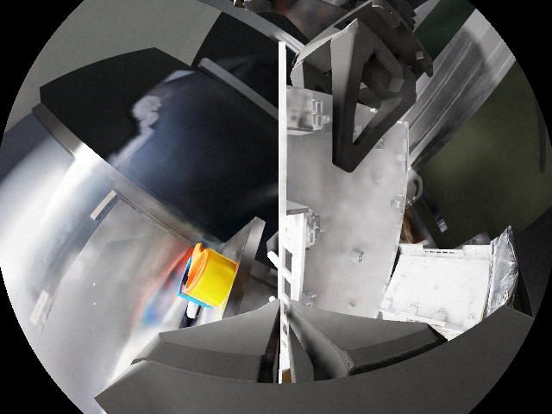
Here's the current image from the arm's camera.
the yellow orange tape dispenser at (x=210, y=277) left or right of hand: left
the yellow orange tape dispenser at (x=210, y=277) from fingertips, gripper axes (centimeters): left by 10, down by 5, forward by 17
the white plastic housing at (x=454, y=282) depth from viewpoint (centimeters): 24
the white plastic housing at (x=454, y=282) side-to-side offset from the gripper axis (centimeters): right by 34
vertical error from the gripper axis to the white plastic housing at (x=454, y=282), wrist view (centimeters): down by 9
